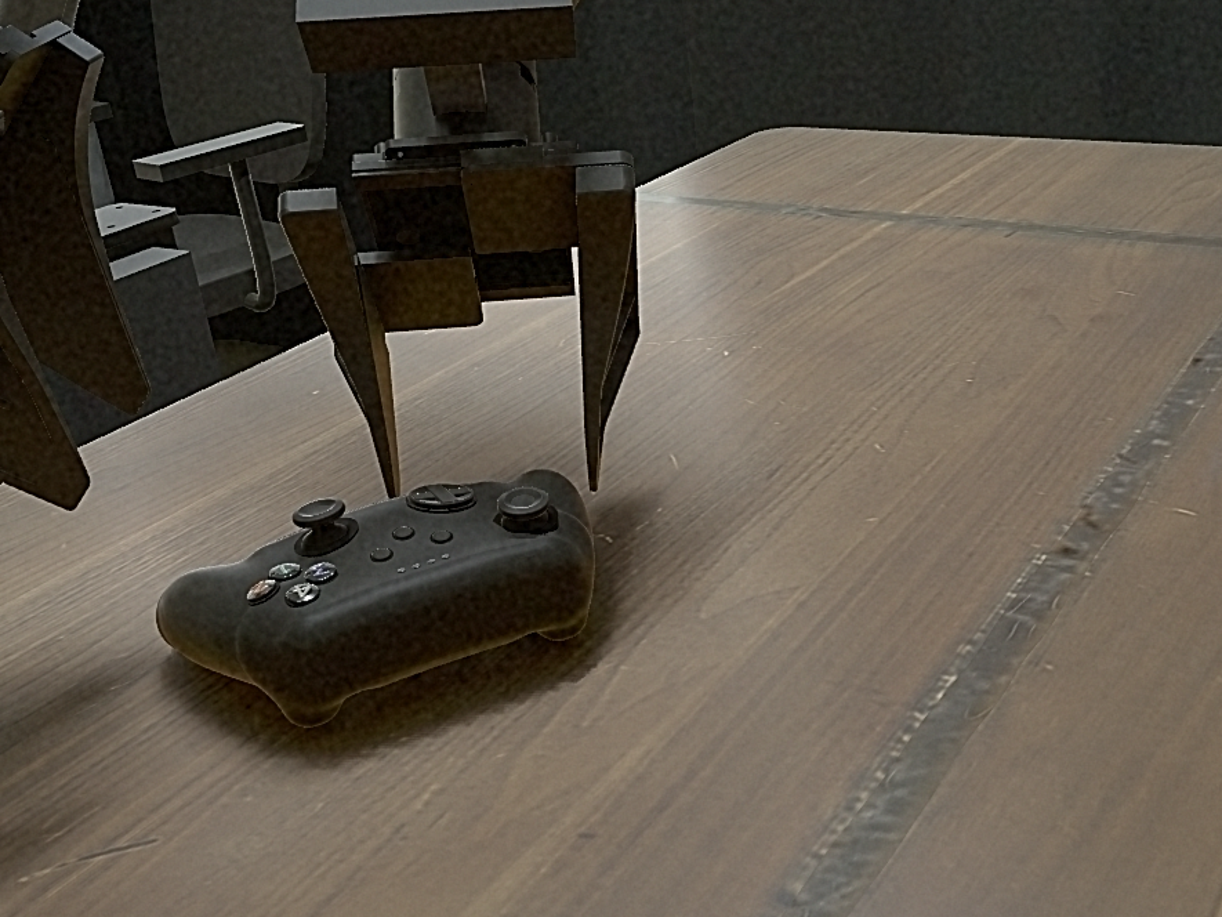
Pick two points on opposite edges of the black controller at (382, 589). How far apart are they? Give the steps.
Actual span ≈ 14.0 cm
Edge pixels: (187, 657), (589, 518)
Apparent span = √((589 − 187)² + (657 − 518)²) = 425 px
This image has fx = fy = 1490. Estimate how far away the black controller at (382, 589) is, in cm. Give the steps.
Depth = focal length × actual span ÷ apparent span = 1490 × 14.0 ÷ 425 = 49.1 cm
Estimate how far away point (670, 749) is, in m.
0.456
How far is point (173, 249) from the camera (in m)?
1.072
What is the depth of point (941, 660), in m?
0.486
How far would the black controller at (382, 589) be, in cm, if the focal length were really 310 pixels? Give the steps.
Depth = focal length × actual span ÷ apparent span = 310 × 14.0 ÷ 425 = 10.2 cm
